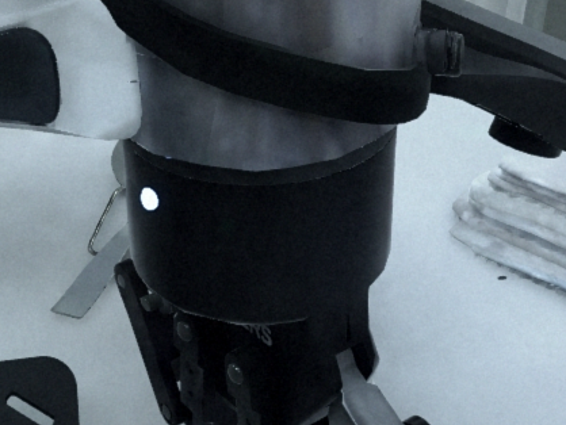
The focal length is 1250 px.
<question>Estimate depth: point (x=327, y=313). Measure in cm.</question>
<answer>33.4cm</answer>
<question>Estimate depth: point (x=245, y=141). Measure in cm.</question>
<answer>29.3cm</answer>
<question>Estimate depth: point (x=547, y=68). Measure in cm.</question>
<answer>34.1cm</answer>
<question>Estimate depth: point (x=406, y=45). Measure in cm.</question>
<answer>31.0cm</answer>
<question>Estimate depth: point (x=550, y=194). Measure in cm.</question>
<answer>61.4cm</answer>
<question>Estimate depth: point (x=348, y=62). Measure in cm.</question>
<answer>29.3cm</answer>
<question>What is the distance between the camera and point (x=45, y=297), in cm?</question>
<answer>59.0cm</answer>
